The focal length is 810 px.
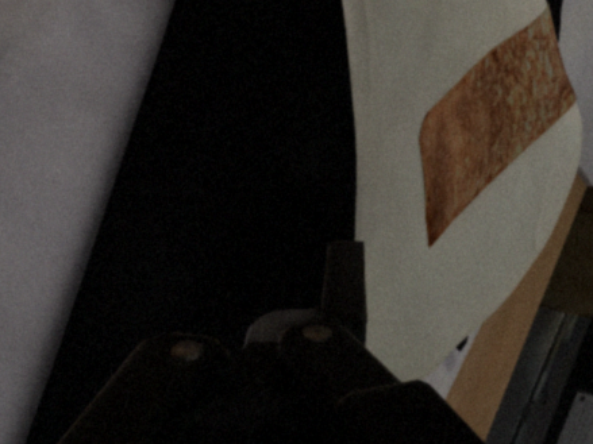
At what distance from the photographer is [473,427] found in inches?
19.17

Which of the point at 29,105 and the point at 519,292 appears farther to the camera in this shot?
the point at 519,292

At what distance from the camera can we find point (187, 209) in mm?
241

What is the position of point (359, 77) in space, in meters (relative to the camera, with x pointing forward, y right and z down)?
(0.214, 0.017, -0.038)

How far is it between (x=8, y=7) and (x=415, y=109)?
0.118m

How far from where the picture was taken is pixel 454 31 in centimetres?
28.0

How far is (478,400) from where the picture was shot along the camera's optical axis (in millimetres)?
487

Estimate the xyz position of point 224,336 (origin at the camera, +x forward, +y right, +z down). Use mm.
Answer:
(259, -23, 37)

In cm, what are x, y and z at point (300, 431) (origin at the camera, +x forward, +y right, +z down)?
(11.7, 0.1, 3.0)

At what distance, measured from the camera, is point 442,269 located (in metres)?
0.293

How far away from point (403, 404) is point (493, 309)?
282mm

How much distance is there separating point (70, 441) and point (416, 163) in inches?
7.03

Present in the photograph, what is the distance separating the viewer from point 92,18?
0.732ft

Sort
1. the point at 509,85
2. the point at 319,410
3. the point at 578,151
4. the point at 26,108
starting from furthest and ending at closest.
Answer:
the point at 578,151
the point at 509,85
the point at 26,108
the point at 319,410

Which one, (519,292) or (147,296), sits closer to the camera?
(147,296)

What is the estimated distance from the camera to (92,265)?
0.223 meters

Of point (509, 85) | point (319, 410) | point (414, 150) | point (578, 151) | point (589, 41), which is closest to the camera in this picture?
point (319, 410)

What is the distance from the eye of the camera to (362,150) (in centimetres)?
22.3

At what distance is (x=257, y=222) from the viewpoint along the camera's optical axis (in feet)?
0.863

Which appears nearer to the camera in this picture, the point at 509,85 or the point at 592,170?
the point at 509,85

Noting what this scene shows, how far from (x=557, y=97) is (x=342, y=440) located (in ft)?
1.033

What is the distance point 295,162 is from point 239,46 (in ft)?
0.145

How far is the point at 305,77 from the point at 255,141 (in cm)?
2.9
